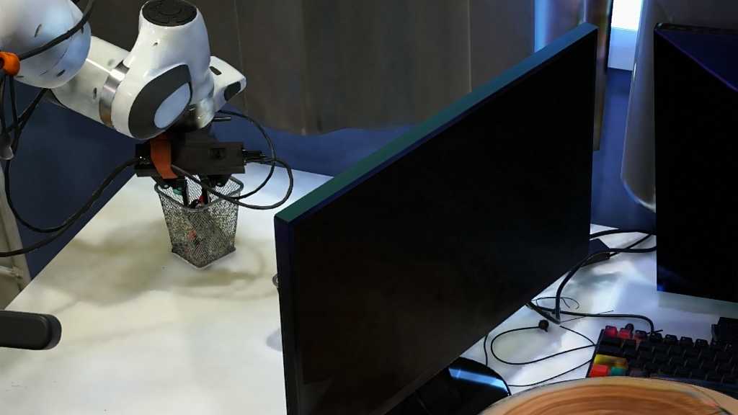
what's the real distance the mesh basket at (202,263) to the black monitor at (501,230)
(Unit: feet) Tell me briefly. It's about 1.7 feet.
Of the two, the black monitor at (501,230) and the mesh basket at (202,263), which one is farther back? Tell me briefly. The mesh basket.
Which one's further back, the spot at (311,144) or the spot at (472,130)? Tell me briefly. I think the spot at (311,144).
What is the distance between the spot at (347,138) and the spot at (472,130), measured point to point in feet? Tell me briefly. Approximately 2.2 feet.
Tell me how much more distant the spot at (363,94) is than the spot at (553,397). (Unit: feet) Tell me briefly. Roughly 1.3 feet farther from the camera.
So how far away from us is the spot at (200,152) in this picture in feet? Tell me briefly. Maybe 7.4 feet.
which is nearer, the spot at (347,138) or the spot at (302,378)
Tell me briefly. That's the spot at (302,378).
